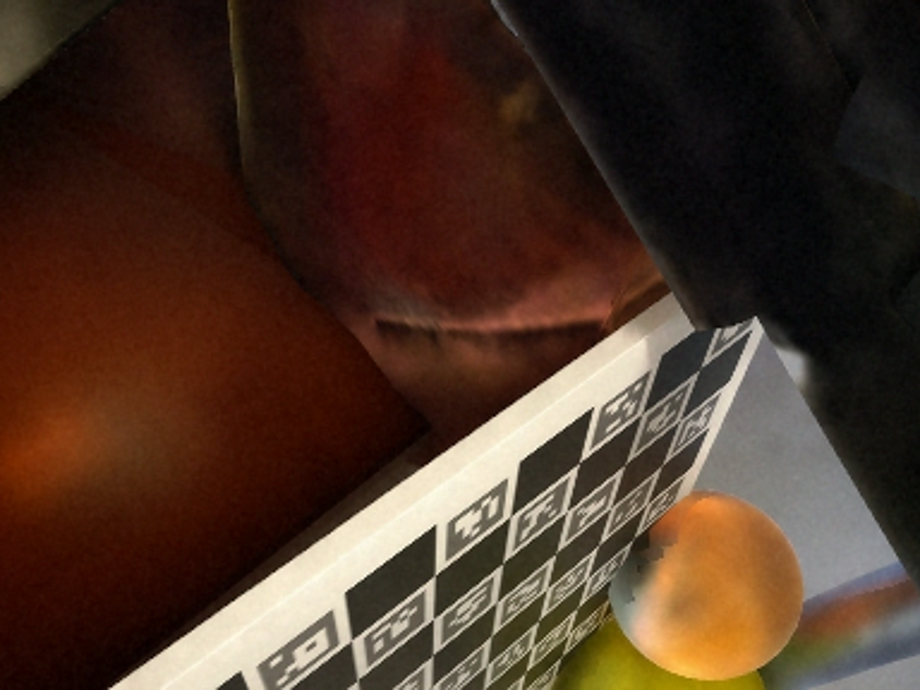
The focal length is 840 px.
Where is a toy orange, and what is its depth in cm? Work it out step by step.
Pixel: (729, 588)
Edges: (647, 658), (778, 527)
Apparent size = √((778 - 647)² + (658 - 527)²) = 185 px
Real size ≈ 5.7 cm
Depth = focal length × real size / apparent size = 840 × 5.7 / 185 = 25.9 cm
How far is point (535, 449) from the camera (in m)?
0.156
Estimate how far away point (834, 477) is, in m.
0.372
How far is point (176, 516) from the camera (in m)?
0.191
